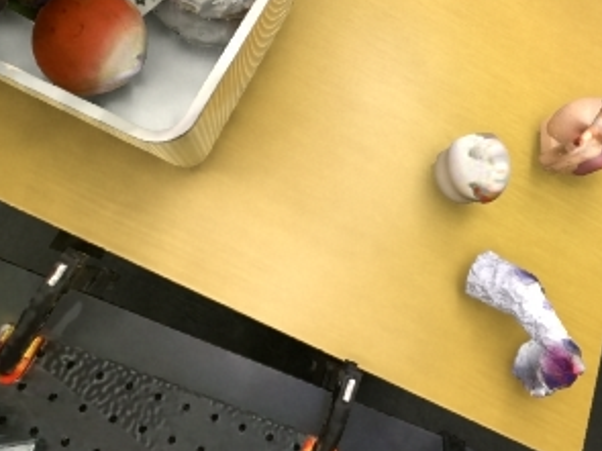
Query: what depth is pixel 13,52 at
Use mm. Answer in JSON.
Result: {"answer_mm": 405}
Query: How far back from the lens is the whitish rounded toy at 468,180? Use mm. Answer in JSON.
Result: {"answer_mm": 448}
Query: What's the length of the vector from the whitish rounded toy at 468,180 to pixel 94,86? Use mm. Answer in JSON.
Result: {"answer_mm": 334}
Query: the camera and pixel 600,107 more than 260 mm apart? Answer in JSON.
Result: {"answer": true}
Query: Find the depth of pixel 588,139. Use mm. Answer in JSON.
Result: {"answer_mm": 448}
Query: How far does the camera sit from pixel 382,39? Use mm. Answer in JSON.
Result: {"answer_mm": 543}
